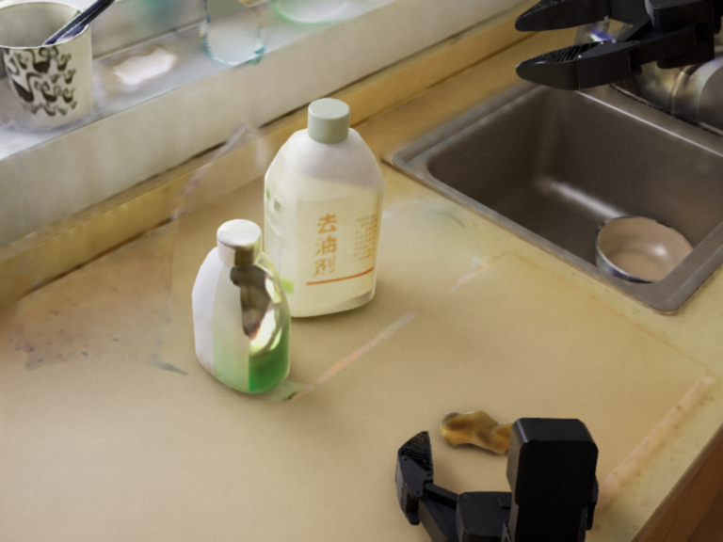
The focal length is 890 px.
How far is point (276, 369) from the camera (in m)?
0.771
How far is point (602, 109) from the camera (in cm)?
126.3
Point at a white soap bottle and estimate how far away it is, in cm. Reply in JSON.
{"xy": [233, 310], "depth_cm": 72.6}
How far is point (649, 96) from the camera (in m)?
1.298
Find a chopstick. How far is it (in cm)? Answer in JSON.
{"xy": [97, 11], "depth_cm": 78.6}
